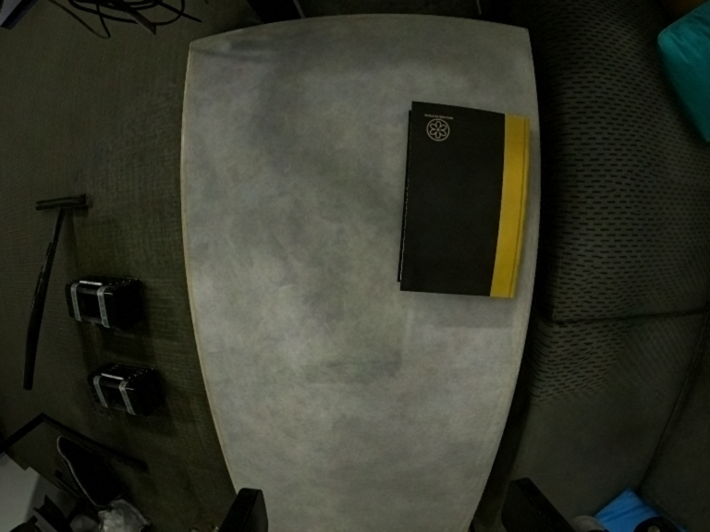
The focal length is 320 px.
Q1. nearer the camera? the spot at (268, 477) or the black rectangular block at (143, 387)
[A] the black rectangular block at (143, 387)
[B] the spot at (268, 477)
A1. [B]

Q2. For this image, determine the depth of the spot at (248, 206).
[A] 450 mm
[B] 108 mm
[C] 53 mm
[D] 220 mm
A2. [A]

Q3. distance from camera to the spot at (447, 195)?
[A] 640 mm
[B] 378 mm
A3. [B]

Q4. Say the depth of the spot at (135, 40).
[A] 808 mm
[B] 1358 mm
A4. [A]

